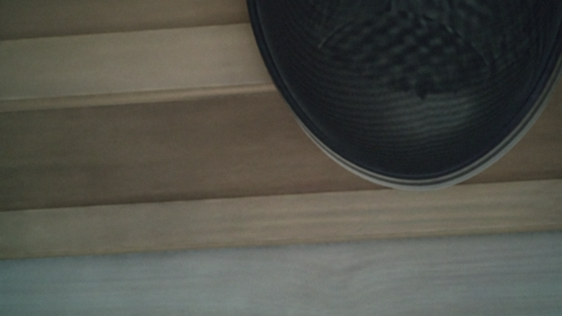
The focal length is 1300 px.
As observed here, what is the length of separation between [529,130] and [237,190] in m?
0.13

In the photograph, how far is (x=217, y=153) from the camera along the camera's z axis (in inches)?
23.08

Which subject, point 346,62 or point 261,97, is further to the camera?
point 261,97

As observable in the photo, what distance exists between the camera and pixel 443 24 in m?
0.33

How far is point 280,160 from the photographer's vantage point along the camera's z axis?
0.58 meters

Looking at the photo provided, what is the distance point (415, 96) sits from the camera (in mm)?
328

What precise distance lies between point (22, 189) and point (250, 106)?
0.11 m

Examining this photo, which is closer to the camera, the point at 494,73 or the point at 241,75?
the point at 494,73

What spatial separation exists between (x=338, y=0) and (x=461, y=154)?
2.06 inches

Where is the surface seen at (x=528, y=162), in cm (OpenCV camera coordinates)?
(10.8, 0.2, 56.8)

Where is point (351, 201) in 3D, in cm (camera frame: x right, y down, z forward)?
(3.1, 1.9, 56.7)

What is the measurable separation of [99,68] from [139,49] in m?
0.01

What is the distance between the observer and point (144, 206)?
577 millimetres

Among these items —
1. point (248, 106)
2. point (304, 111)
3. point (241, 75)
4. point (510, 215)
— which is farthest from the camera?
point (248, 106)

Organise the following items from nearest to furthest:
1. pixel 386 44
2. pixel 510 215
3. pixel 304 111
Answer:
pixel 386 44 < pixel 304 111 < pixel 510 215

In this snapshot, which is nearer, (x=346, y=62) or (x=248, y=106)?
(x=346, y=62)

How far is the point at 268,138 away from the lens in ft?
1.92

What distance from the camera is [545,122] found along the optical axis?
0.57 m

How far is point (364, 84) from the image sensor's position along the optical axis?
1.084 ft

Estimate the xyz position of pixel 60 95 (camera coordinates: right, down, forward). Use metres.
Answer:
(-0.067, -0.019, 0.396)

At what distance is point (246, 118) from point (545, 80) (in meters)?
0.25

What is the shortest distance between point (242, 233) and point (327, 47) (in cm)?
24.2

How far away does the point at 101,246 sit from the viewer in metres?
0.57
